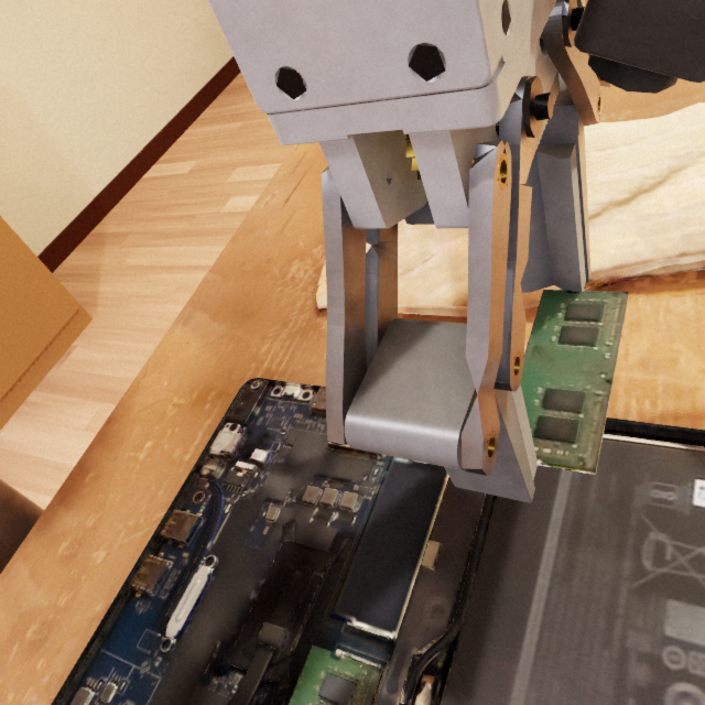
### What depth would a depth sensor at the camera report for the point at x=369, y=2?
About 80 mm.

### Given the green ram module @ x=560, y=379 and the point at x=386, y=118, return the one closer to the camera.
The point at x=386, y=118.

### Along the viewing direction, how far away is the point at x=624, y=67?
About 108 mm.

